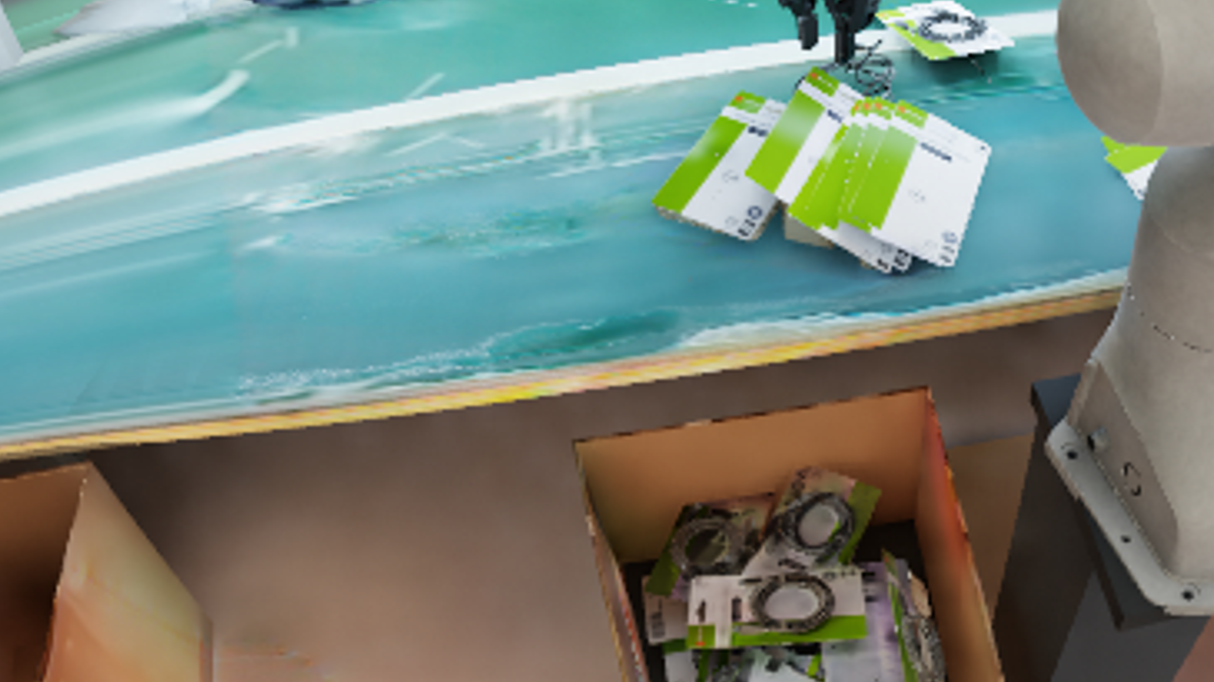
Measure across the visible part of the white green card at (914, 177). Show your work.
Physical size ≈ 10.0 cm
Opposite edges: (872, 156), (970, 206)
Size in the image = sqrt((970 - 872)^2 + (206 - 156)^2) = 110 px
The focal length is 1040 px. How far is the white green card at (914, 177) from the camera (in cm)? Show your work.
Distance from the camera = focal length * physical size / size in the image = 1040 * 10.0 / 110 = 94.5 cm
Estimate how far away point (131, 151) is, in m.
1.188
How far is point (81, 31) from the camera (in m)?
1.485
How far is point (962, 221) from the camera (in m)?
0.899
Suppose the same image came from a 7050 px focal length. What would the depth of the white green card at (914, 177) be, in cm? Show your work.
Distance from the camera = focal length * physical size / size in the image = 7050 * 10.0 / 110 = 640.9 cm
